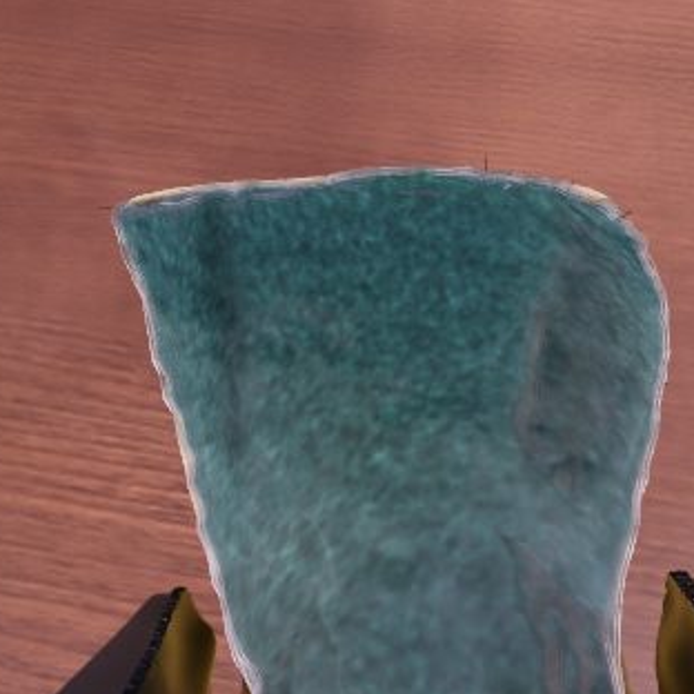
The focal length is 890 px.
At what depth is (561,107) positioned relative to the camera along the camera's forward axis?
189mm

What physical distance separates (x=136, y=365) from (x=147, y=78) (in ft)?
0.207

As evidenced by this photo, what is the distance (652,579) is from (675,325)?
0.052 metres

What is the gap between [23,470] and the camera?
0.622 feet

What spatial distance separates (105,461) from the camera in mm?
189

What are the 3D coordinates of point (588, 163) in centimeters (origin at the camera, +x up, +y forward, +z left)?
(3.9, 18.8, -5.2)

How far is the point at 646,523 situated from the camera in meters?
0.183

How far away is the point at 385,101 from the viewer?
191 millimetres

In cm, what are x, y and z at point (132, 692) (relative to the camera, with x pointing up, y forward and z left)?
(-2.6, 6.9, 1.6)

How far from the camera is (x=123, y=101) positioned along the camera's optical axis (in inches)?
7.63

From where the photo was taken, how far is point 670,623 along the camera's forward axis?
0.089m

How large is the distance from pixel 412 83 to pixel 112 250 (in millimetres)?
74

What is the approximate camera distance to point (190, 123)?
0.633ft

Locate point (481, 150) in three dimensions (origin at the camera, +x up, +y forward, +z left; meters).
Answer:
(0.043, 0.189, -0.029)

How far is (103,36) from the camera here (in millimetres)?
195
